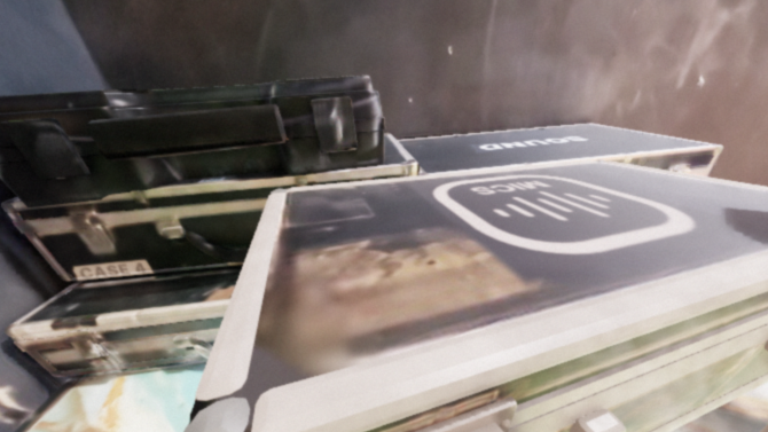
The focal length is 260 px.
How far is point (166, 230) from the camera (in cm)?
33.2
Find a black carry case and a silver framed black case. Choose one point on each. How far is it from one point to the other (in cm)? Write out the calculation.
Black carry case: pixel (265, 132), depth ~ 27.1 cm
Silver framed black case: pixel (336, 323), depth ~ 5.8 cm
Offset across the image ~ 18.4 cm
Depth offset = 27.1 - 5.8 = 21.3 cm
Straight-line distance = sqrt(offset across the image**2 + depth offset**2) = sqrt(18.4**2 + 21.3**2) = 28.1 cm
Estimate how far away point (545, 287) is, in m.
0.069
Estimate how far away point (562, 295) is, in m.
0.066
